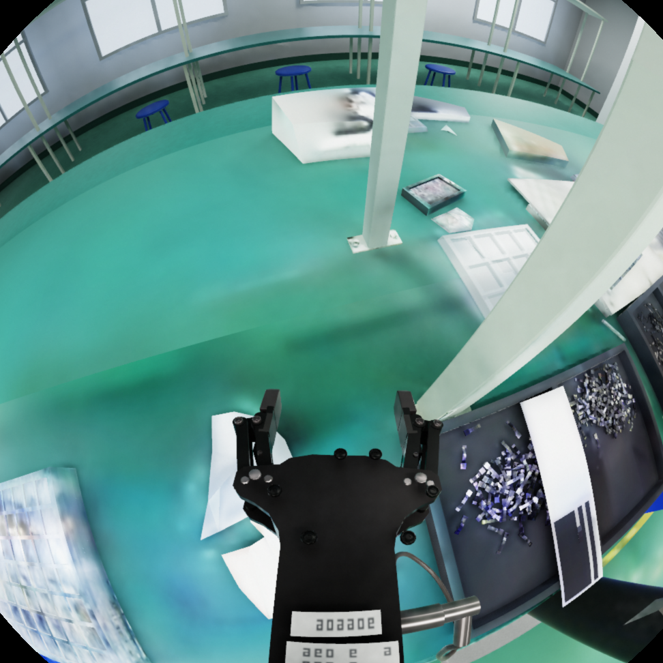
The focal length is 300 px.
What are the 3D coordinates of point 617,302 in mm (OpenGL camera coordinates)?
(596, 63, -427)

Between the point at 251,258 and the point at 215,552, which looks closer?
the point at 215,552

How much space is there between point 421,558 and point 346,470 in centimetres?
29.7

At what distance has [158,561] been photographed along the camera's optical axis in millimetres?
281

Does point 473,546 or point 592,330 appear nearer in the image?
point 473,546

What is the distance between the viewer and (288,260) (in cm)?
49.6

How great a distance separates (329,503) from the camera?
10.8cm

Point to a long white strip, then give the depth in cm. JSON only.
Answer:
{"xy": [548, 433], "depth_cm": 31.4}

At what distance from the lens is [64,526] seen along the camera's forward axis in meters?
0.245

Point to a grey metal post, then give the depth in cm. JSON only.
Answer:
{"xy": [586, 241], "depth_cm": 9.8}

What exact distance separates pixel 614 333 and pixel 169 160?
3.902ft

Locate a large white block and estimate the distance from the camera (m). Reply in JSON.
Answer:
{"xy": [305, 125], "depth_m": 0.558}

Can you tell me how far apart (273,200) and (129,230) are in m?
0.347

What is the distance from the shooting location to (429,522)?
0.976 ft

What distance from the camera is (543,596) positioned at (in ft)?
0.693

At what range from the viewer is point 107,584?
0.806 feet

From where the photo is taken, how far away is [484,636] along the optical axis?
22.0 cm

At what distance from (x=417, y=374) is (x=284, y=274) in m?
0.261

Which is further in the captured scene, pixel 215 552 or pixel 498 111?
pixel 498 111

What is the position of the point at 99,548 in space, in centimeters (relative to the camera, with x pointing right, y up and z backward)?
(-35.8, -32.9, -27.7)
